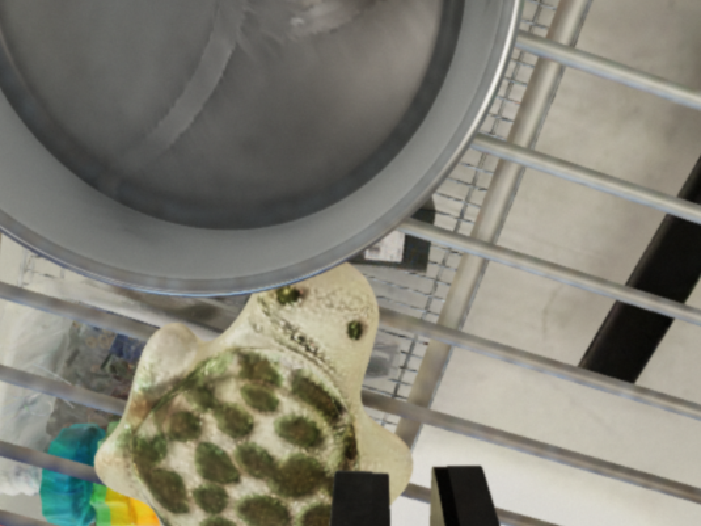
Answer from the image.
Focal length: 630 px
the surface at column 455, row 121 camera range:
3.8 in
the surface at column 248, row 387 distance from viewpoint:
4.3 in
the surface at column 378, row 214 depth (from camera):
3.9 in
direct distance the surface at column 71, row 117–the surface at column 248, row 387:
2.5 in
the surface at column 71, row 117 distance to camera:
4.8 in
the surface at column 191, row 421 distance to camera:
4.3 in
